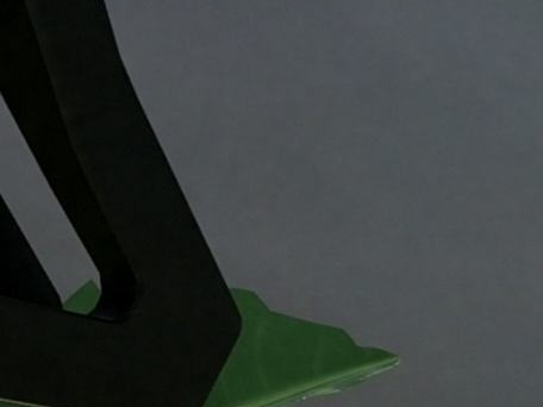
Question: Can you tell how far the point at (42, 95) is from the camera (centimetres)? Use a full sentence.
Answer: The point at (42, 95) appears at a camera distance of 19.9 cm.

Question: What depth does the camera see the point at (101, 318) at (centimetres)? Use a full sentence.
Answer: The distance from the camera to the point at (101, 318) is 20.6 cm.

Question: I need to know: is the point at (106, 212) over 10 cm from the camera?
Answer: yep

